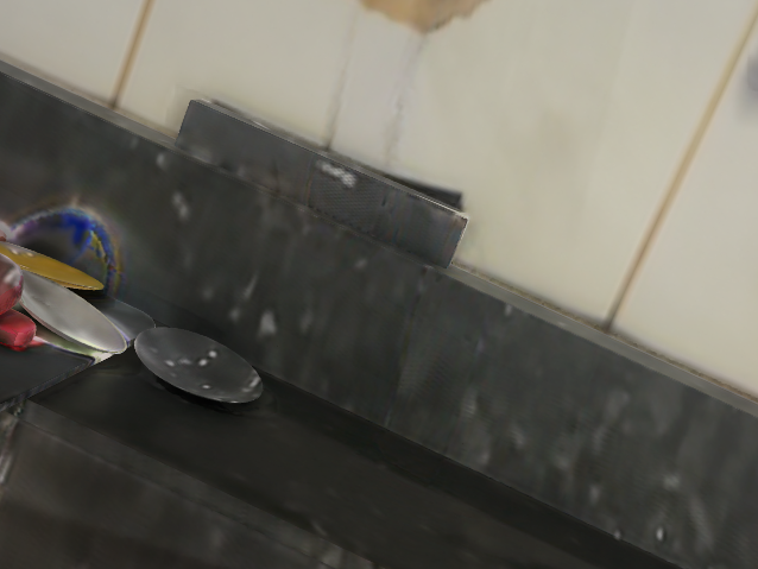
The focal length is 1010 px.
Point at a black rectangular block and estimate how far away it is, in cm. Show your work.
Position in the image: (415, 226)
Edges: (183, 122), (459, 242)
Apparent size = √((459 - 183)² + (242 - 122)²) = 301 px
True size ≈ 13.4 cm
Depth = focal length · true size / apparent size = 1010 · 13.4 / 301 = 45.0 cm
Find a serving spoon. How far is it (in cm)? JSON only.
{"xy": [69, 308], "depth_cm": 41.4}
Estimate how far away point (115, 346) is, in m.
0.402
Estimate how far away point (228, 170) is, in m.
0.447
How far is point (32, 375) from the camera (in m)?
0.361
